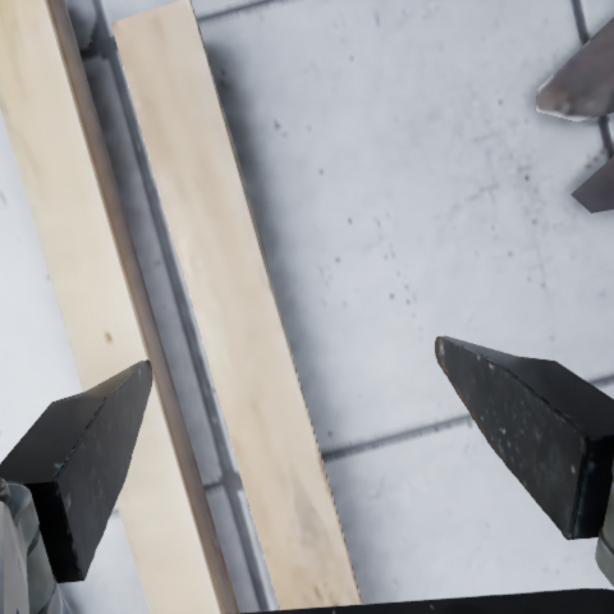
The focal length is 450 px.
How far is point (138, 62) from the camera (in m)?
0.165
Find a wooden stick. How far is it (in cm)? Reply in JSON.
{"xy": [297, 504], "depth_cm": 17.3}
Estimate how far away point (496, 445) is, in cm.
9.8
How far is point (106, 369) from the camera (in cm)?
17.3
